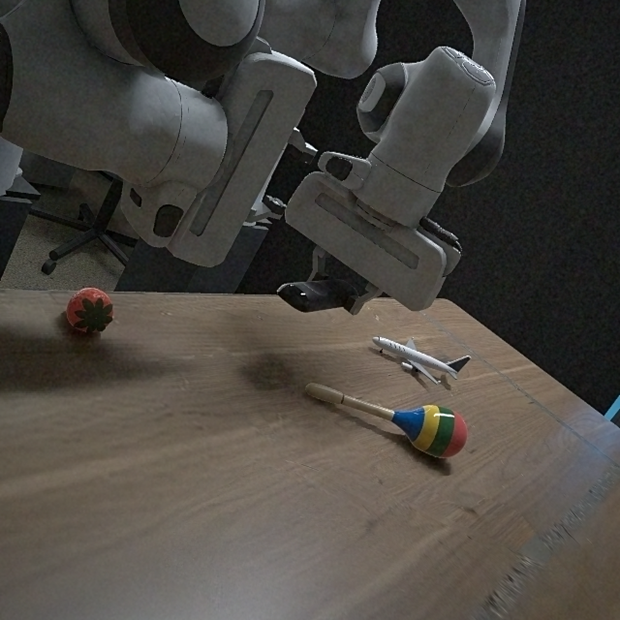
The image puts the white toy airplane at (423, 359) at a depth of 41.4 inches.
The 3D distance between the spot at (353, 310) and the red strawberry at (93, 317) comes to 11.6 inches.
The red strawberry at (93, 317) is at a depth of 26.3 inches.
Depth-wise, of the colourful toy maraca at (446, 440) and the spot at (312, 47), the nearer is the colourful toy maraca at (446, 440).
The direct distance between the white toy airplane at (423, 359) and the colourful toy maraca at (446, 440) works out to 10.1 inches.
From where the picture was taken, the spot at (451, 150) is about 29.5 inches away.
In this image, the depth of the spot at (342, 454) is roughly 28.9 inches.
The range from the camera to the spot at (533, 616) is 25.9 inches.
